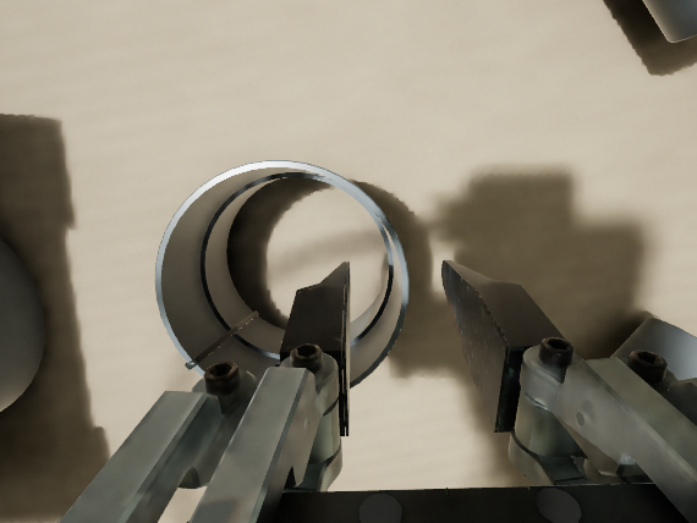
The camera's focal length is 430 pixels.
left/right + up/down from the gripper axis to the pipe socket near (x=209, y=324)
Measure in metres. 0.065m left; 0.024m down
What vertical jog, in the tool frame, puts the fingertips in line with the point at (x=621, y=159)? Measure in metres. 0.024m up
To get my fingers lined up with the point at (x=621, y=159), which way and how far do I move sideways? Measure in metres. 0.103m right
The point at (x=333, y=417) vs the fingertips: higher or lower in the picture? lower
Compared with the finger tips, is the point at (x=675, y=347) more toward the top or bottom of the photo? bottom
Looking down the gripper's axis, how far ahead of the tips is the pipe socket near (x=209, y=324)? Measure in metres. 0.009m
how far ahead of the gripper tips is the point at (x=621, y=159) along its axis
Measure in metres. 0.060m
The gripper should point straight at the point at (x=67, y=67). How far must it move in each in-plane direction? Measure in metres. 0.128m left; 0.060m up
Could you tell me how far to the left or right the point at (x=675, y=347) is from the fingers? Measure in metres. 0.105m right
